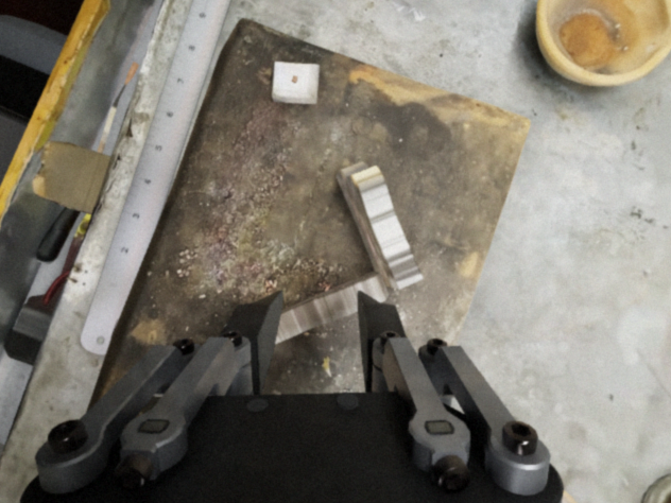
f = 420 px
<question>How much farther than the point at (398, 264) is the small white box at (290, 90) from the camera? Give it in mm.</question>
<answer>around 42 mm</answer>
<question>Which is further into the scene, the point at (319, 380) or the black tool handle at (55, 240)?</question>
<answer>the black tool handle at (55, 240)</answer>
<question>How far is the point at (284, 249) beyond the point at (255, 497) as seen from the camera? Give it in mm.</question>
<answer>around 205 mm</answer>
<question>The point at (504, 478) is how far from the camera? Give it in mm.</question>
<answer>around 69 mm</answer>
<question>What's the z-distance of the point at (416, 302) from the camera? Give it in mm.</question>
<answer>around 275 mm</answer>
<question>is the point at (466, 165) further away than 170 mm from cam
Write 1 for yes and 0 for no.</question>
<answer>1</answer>
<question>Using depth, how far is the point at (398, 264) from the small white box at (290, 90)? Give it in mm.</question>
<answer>around 135 mm</answer>
